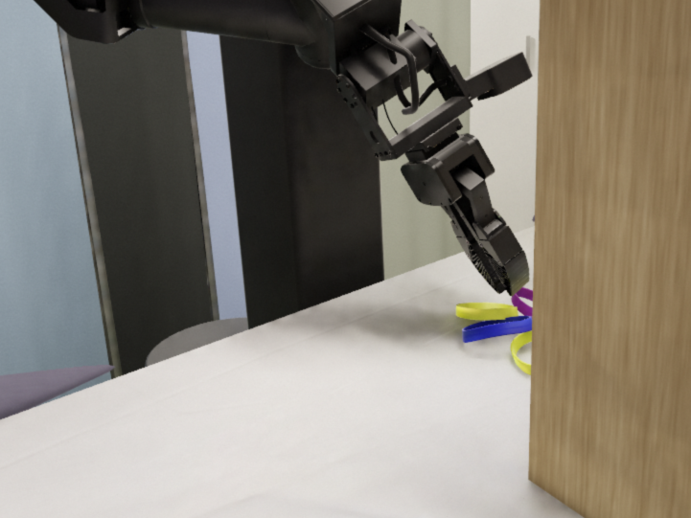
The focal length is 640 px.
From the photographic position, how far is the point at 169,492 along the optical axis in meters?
0.469

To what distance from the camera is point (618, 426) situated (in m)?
0.371

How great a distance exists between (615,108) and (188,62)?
59.03 inches

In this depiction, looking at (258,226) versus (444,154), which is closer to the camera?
(444,154)

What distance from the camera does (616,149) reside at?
1.084 feet

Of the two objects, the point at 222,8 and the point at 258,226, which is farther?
the point at 258,226

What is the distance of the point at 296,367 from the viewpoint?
0.633 m

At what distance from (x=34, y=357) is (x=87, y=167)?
461 mm

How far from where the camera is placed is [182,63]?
162.6cm

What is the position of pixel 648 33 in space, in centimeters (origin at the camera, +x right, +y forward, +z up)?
(14.8, 30.0, 11.0)

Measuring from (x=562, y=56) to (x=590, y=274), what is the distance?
125mm

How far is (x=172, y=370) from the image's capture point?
0.644 meters

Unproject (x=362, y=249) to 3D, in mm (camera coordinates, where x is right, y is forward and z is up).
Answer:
(24, 887, 14)

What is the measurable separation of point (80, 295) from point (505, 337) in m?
1.228

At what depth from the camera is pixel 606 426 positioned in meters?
0.379

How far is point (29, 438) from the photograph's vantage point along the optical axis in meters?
0.548

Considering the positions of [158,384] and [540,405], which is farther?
[158,384]

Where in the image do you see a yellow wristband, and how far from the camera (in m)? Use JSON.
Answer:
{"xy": [472, 309], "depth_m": 0.672}
